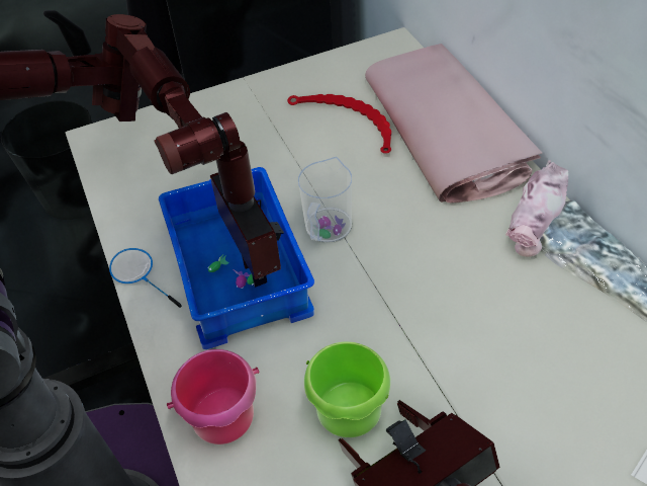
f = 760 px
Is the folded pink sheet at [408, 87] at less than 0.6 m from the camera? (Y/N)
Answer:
N
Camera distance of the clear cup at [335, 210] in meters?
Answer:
1.29 m
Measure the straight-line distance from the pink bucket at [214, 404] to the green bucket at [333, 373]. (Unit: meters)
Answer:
0.19 m
